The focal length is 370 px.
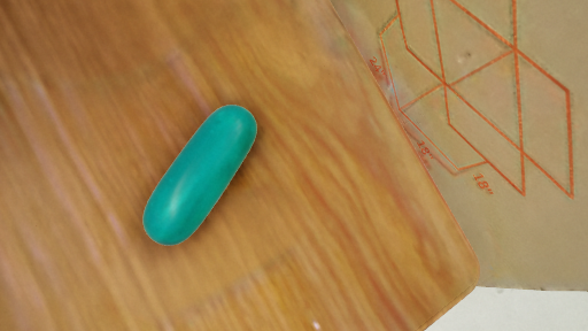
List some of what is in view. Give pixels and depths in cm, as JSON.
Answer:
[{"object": "teal toy cucumber", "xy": [167, 224], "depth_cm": 15.2}]

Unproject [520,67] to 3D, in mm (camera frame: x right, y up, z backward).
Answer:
(109, 47, -177)

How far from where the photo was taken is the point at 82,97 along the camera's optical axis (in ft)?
0.559

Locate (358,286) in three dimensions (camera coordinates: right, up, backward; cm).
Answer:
(3.3, -6.1, -18.7)

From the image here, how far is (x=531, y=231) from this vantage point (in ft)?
0.688

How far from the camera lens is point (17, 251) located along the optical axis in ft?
0.503

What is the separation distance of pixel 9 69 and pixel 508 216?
0.268 m

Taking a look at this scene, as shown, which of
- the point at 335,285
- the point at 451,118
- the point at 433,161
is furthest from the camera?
the point at 433,161

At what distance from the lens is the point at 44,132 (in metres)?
0.164

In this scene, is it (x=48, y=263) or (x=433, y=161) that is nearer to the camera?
(x=48, y=263)

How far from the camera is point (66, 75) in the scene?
0.559 feet

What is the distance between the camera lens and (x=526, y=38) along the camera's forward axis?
0.557 feet

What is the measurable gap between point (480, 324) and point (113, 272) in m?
1.143

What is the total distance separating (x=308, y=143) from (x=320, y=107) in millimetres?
21

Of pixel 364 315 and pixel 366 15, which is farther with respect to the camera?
pixel 366 15

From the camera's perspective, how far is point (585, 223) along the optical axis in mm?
186

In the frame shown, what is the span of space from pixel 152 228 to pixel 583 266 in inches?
8.48

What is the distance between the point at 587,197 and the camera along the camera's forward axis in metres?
0.180
